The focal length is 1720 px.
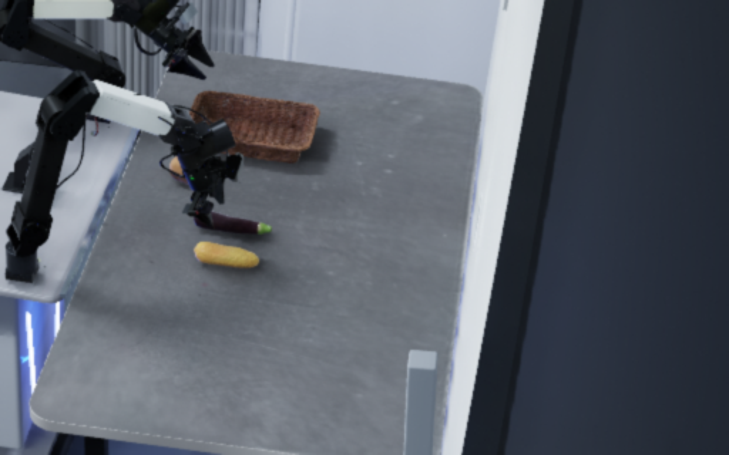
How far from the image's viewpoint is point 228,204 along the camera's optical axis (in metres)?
3.750

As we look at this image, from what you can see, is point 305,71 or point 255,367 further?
point 305,71

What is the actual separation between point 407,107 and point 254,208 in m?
0.573

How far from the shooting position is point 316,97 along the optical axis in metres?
4.133

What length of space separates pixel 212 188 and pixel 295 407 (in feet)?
1.737

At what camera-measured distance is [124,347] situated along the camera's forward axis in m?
3.337

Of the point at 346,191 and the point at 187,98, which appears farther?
the point at 187,98

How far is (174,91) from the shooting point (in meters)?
4.103

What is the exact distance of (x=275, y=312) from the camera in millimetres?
3462

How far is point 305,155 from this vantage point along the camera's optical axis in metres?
3.926

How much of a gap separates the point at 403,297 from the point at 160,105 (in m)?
0.636

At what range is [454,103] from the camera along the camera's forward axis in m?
4.162

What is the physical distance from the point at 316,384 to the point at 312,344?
0.118 metres

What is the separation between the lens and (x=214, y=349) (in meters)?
3.355

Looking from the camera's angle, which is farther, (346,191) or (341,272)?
(346,191)

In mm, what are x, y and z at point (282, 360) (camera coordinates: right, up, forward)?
(-159, -259, 3343)

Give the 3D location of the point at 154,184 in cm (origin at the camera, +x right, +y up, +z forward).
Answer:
(-46.3, 9.6, 378.8)
